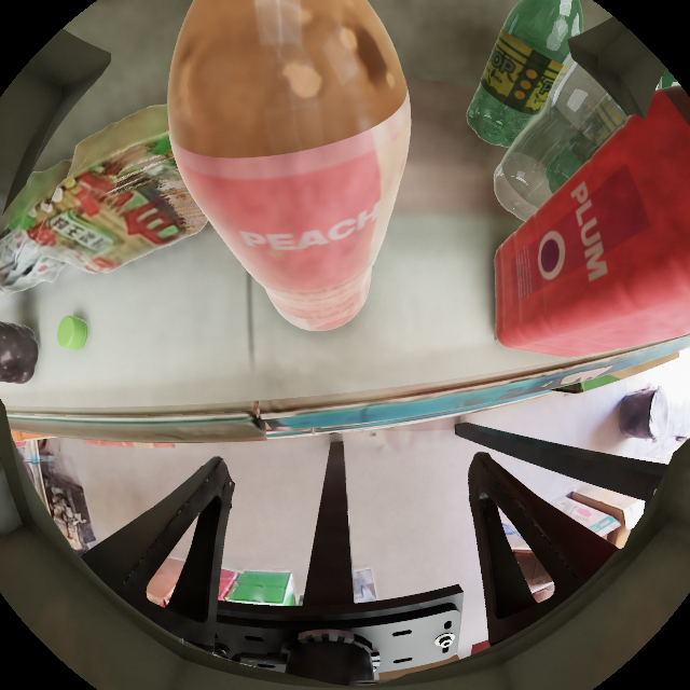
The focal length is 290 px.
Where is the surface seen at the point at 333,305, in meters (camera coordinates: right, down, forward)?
(-0.005, -0.019, 0.140)

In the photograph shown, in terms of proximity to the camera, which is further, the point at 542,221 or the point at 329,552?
the point at 329,552

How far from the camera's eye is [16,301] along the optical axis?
19.5 centimetres

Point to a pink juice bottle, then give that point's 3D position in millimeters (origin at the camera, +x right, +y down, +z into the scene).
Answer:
[257, 120], at (-14, -37, 37)

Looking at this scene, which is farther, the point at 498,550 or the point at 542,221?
the point at 542,221

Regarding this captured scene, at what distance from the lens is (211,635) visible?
56 millimetres

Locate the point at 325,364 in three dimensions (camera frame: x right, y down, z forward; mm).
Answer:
(-13, 13, 192)

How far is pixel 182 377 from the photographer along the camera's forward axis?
0.620 ft

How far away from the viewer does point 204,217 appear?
17.7cm

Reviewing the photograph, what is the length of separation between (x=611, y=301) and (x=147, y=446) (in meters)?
1.093

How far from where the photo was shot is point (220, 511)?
0.084 meters

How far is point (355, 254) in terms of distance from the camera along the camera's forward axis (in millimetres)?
89

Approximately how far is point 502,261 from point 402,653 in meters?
0.312

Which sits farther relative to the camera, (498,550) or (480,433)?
(480,433)

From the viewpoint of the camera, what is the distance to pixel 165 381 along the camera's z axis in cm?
18.8

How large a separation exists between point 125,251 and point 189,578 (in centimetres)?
20.6

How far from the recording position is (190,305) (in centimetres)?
19.7

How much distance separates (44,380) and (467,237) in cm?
42.2
